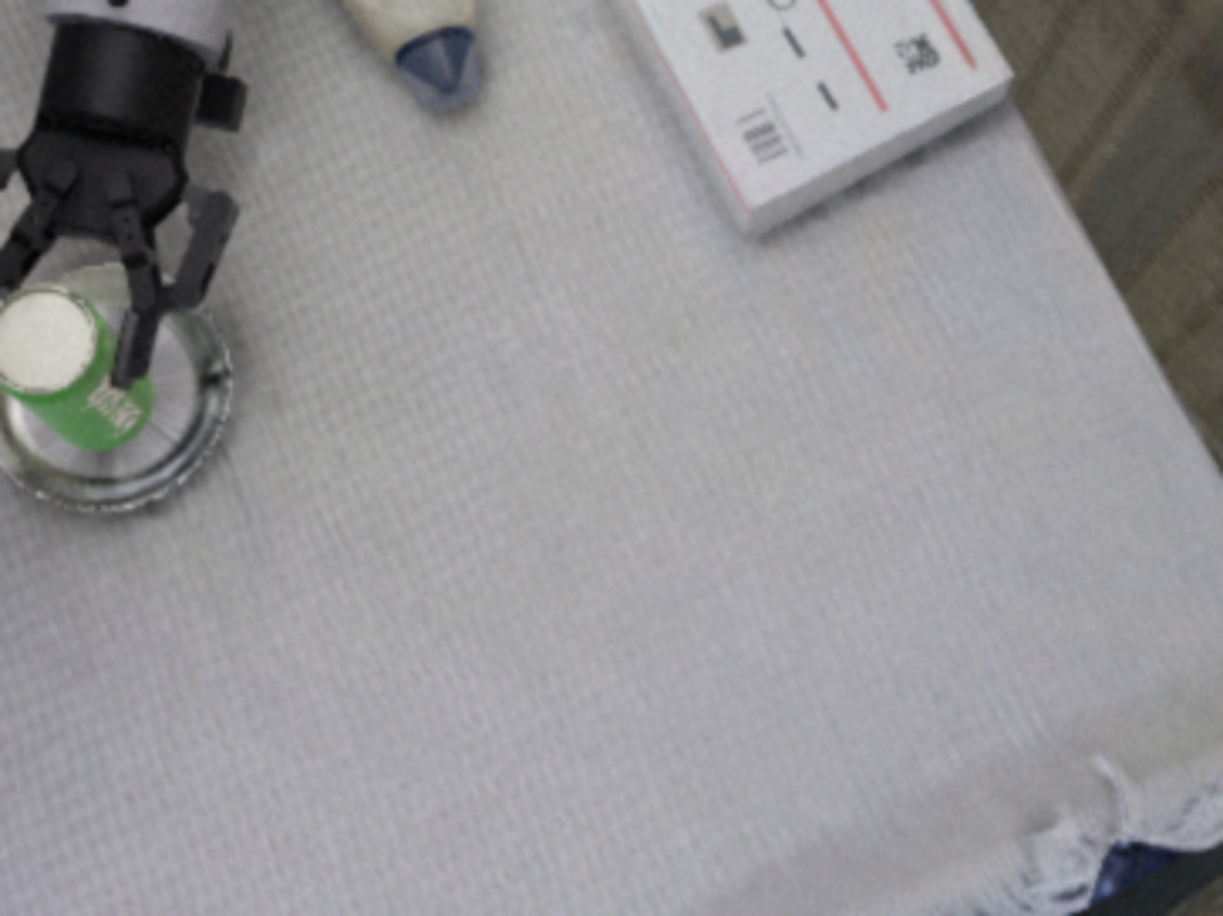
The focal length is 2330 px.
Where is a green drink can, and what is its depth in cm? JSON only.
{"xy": [38, 341], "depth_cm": 110.1}
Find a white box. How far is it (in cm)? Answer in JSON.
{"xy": [769, 89], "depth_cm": 125.6}
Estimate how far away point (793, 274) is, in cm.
127.7
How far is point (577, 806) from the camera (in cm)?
120.7
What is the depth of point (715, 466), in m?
1.25
